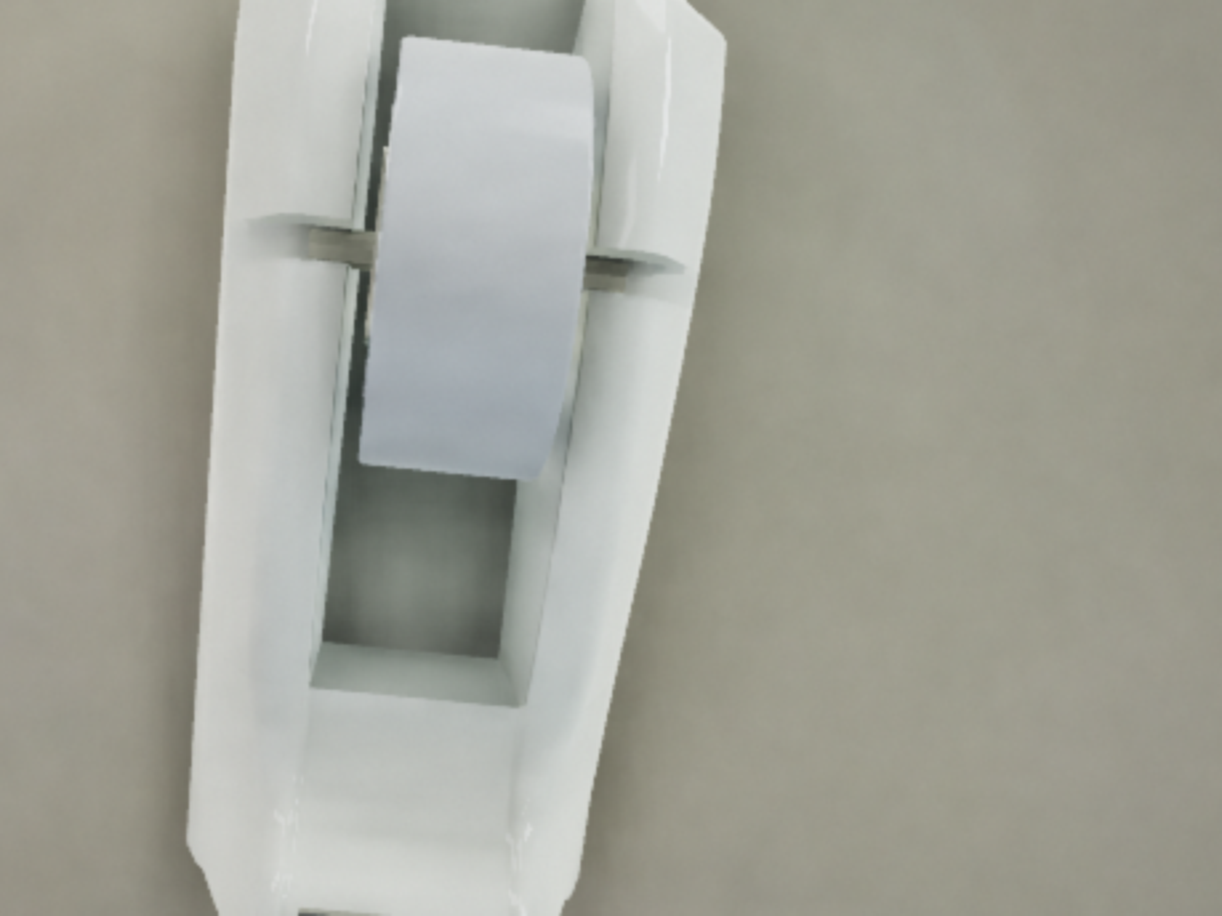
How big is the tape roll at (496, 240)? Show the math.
Real size ~ 4.1 cm
Edge pixels: (458, 473), (503, 48)
Size in pixels = sqrt((503 - 458)**2 + (473 - 48)**2) = 427 px
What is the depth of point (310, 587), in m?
0.15
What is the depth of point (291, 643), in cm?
15.5
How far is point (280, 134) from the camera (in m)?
0.14
